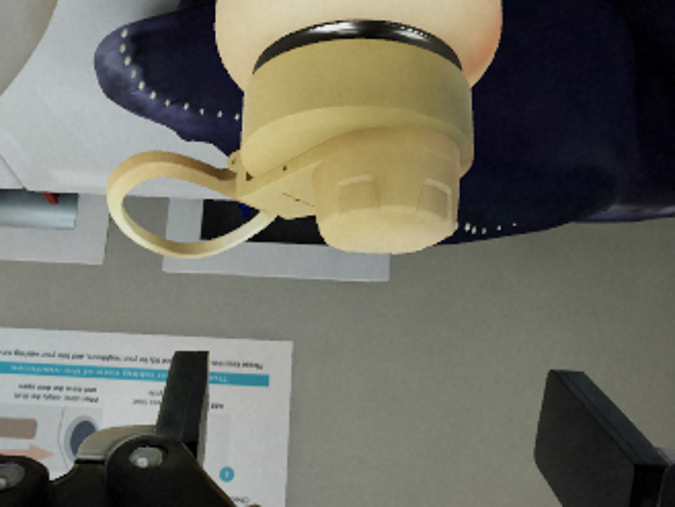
Could you estimate how far the surface at <366, 239> is from the camera? Report lengths in inches.
around 9.3 inches
I need to know: is the surface at <413, 167> nearer the camera than the surface at <202, 300> is? Yes or no?
yes
Would the surface at <333, 79> be more than 20 inches from the camera in this shot? Yes or no?
no
Which object, the surface at <179, 491> or the surface at <470, 403>, has more distance to the camera?
the surface at <470, 403>
